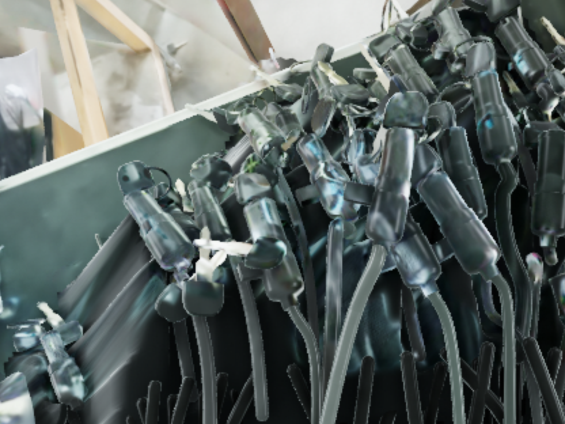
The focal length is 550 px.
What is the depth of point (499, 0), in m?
0.383
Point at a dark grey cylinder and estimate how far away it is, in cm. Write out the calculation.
Position in the image: (395, 156)
Endpoints: (369, 237), (387, 129)
Apparent span = √((387 - 369)² + (237 - 129)²) = 109 px
Real span ≈ 5.6 cm
Distance = focal length · real span / apparent span = 550 · 5.6 / 109 = 28.3 cm
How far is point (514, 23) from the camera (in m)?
0.383
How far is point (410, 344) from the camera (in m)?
0.315
